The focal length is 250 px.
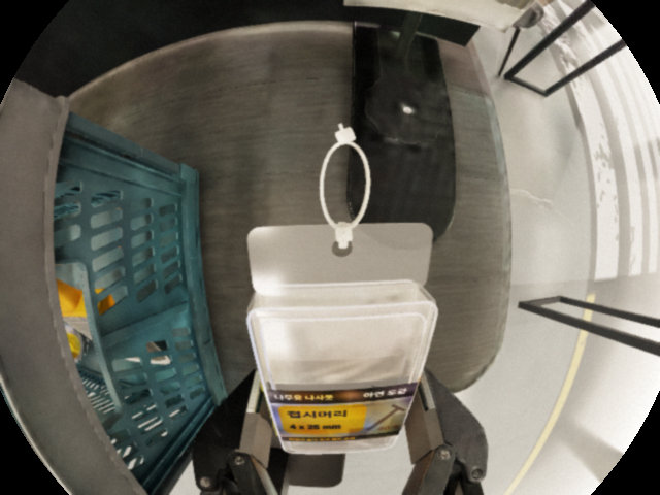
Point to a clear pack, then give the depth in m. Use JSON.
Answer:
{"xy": [366, 367], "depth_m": 0.078}

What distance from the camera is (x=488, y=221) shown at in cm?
16.4

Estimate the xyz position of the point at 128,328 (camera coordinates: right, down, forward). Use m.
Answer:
(-0.097, 0.039, 0.087)

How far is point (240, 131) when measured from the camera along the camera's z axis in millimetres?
162

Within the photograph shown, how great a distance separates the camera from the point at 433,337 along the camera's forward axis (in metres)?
0.167

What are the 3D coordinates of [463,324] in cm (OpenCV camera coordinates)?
(10.4, 6.0, 16.7)

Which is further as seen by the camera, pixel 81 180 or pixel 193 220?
pixel 193 220

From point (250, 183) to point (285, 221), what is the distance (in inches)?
1.48

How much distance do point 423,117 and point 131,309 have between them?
219mm

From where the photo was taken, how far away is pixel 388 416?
8.7cm

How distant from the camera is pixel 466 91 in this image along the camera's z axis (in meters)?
0.160

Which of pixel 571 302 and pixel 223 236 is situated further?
pixel 571 302

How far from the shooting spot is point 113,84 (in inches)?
6.26

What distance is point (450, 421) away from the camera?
0.068 metres

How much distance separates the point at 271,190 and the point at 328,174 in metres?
0.040

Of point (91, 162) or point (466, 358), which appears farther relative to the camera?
point (466, 358)

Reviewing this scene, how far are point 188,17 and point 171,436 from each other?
32.1cm

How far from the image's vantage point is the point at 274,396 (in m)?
0.080
